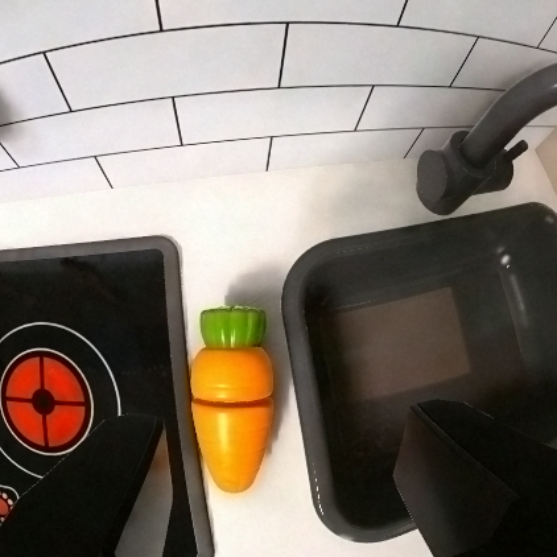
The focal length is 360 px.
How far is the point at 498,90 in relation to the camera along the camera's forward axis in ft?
0.557

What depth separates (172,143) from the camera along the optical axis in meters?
0.172

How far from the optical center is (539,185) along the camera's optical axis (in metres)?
0.243

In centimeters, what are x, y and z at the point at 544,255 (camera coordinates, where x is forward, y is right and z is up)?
(24.9, 22.4, 0.6)

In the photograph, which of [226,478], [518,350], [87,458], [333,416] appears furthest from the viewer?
[518,350]

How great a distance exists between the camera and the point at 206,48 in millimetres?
118

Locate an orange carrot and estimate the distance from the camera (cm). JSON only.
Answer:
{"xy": [242, 424], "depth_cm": 14.4}

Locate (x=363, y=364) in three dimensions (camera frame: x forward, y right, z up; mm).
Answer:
(254, 61, -64)

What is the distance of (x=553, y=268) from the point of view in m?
0.242

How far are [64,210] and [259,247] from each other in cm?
12.4

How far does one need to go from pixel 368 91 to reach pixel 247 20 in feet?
0.253

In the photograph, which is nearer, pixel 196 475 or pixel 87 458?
pixel 87 458

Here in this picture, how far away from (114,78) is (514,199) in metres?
0.277

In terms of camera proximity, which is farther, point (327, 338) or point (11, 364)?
point (327, 338)

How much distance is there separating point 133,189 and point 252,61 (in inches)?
4.52

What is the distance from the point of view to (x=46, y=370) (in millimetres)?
165

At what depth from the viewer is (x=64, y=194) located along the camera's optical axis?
19.7 centimetres

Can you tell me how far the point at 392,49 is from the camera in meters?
0.133

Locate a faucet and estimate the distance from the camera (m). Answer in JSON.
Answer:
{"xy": [498, 118], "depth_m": 0.145}
